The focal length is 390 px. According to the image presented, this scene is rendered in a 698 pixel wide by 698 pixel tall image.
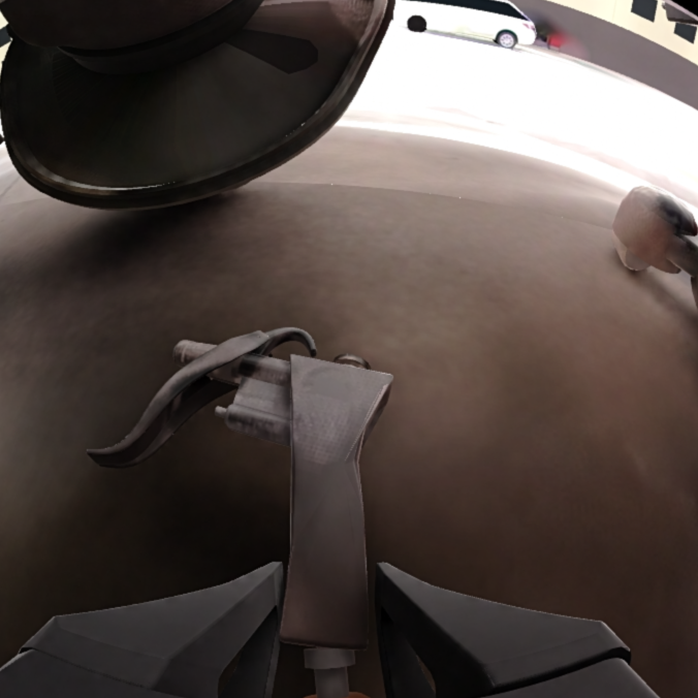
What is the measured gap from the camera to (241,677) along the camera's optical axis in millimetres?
64

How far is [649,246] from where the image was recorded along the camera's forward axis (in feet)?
0.781

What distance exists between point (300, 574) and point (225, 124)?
29.1cm

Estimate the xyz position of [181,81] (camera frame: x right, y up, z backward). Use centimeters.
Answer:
(-13.1, 21.4, -23.5)

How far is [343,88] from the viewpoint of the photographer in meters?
0.244

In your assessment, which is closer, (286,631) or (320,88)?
(286,631)

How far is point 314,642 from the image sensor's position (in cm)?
7.9

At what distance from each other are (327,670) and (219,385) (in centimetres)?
11.2

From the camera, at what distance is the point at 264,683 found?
64mm

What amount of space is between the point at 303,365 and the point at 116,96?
0.283 metres

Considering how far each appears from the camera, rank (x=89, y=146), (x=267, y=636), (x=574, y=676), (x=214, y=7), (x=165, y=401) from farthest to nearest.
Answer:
(x=89, y=146) > (x=214, y=7) > (x=165, y=401) > (x=267, y=636) > (x=574, y=676)

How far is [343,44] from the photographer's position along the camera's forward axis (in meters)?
0.250

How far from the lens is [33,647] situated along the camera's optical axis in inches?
0.89

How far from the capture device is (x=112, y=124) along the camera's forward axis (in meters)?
0.228

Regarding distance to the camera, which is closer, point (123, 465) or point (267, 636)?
point (267, 636)

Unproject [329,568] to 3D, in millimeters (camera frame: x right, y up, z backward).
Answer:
(-5, -59, -93)

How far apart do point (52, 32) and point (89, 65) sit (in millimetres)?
69
